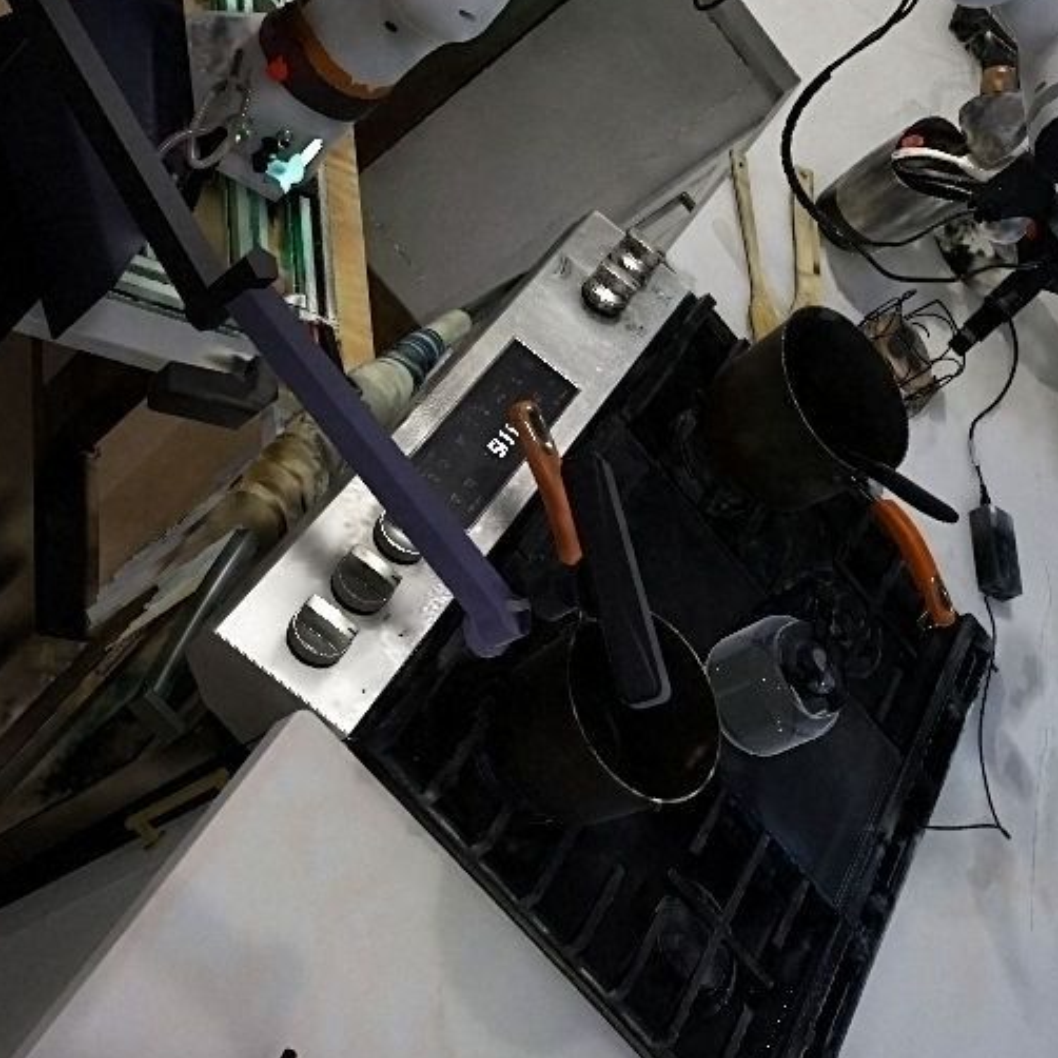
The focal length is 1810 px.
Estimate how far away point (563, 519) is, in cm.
144.1
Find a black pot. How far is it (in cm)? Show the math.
Location: (825, 401)
Endpoints: (751, 346), (952, 603)
Size in the image = sqrt((952 - 751)**2 + (603 - 346)**2) = 326 px
Real size ~ 32.7 cm
Depth = focal length * real size / size in the image = 1810 * 32.7 / 326 = 181.6 cm
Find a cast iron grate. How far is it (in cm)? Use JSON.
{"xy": [877, 601], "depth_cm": 195.4}
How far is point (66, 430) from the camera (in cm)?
224.8
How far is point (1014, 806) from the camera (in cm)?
205.4
